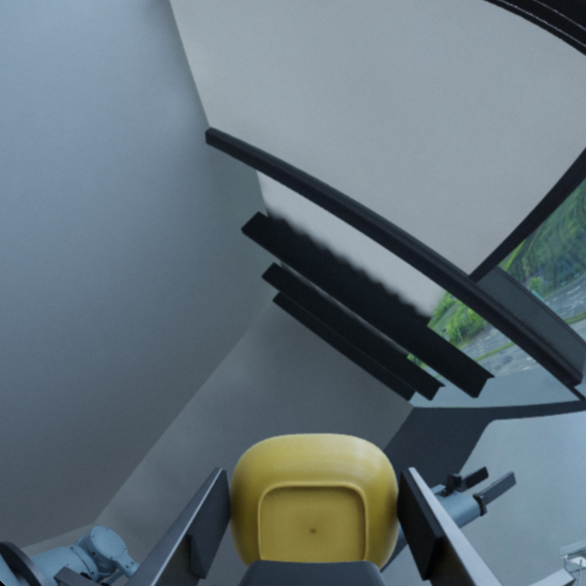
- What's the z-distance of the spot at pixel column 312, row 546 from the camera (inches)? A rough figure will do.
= 4
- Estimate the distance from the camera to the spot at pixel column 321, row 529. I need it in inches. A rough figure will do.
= 4
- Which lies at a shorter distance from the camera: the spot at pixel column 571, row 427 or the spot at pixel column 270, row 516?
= spot at pixel column 270, row 516
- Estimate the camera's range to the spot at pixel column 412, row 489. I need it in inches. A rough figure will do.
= 4
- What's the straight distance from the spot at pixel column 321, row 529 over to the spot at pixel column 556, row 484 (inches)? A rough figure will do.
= 25
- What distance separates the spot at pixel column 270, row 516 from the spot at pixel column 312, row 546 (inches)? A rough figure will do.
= 1
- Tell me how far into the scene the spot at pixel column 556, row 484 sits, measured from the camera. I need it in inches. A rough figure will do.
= 13
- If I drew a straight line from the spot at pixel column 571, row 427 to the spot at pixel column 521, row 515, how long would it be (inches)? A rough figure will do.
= 9
